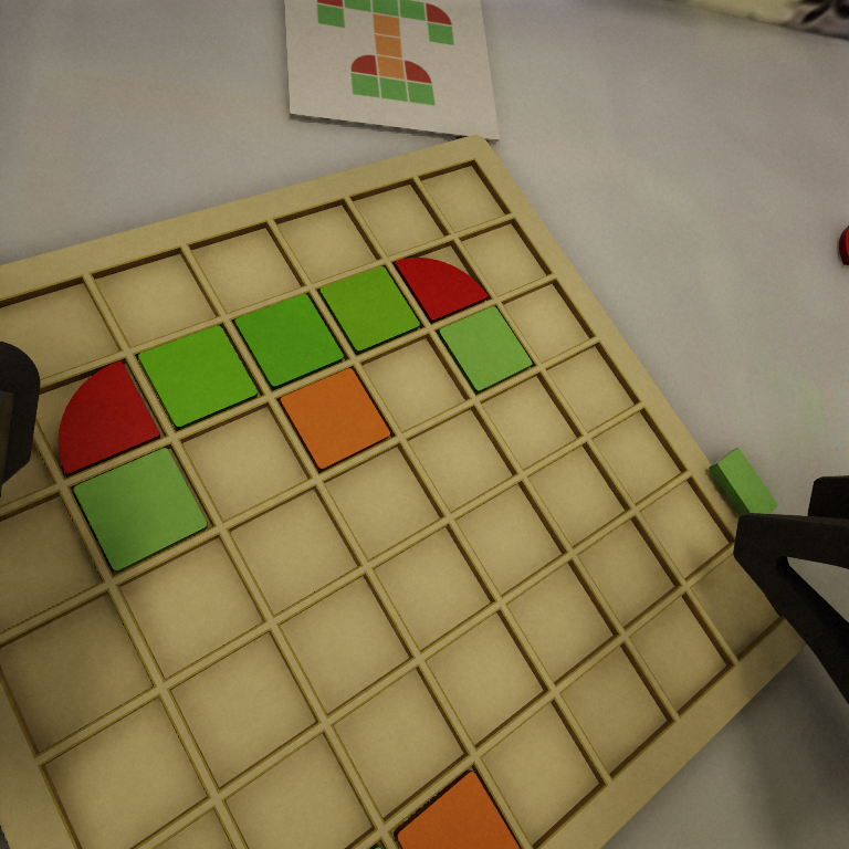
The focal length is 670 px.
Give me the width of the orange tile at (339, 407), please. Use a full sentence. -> The orange tile at (339, 407) is roughly 25 millimetres across.
